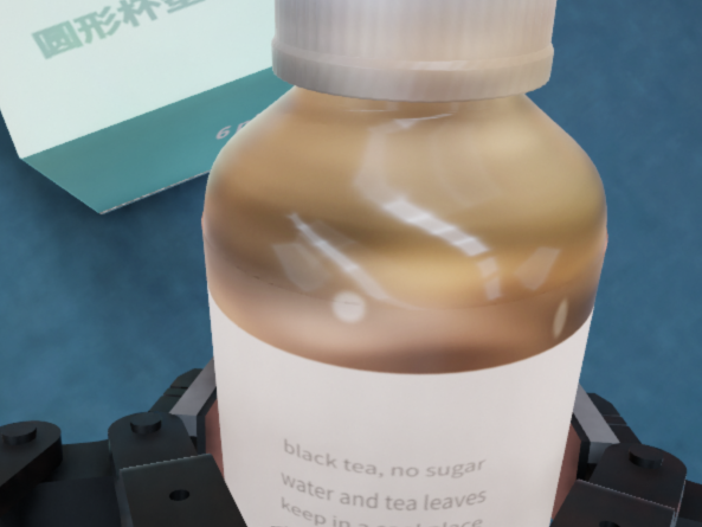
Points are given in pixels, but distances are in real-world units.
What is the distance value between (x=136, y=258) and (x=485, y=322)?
240 mm

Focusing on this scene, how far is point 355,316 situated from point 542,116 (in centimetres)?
4.3

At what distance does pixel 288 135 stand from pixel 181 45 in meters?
0.132

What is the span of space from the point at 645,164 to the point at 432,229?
280mm

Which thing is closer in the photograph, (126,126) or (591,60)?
(126,126)

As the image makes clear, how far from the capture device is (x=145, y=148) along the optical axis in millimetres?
237

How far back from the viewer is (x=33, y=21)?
0.205 m

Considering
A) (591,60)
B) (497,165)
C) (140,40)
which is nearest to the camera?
(497,165)

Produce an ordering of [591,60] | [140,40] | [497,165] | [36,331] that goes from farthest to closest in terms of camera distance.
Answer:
[591,60]
[36,331]
[140,40]
[497,165]

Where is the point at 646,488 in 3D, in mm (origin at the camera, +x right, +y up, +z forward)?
(43, -33, 97)

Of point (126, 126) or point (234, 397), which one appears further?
point (126, 126)

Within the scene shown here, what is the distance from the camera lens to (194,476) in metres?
0.086

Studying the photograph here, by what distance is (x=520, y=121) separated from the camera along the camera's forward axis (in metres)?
0.094

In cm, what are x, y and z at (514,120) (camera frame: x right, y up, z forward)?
(2.3, 2.0, 9.3)

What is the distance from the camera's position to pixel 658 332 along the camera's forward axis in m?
0.316

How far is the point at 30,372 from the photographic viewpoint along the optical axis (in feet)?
0.944

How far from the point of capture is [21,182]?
0.297 meters

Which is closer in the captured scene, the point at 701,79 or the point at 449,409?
the point at 449,409

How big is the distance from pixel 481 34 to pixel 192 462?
2.62 inches

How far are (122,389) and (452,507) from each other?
8.79 inches

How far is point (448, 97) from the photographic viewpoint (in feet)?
0.275

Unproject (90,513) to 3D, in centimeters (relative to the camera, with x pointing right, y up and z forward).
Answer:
(-4.1, -3.9, 10.4)

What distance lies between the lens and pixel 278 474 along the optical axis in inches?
4.08
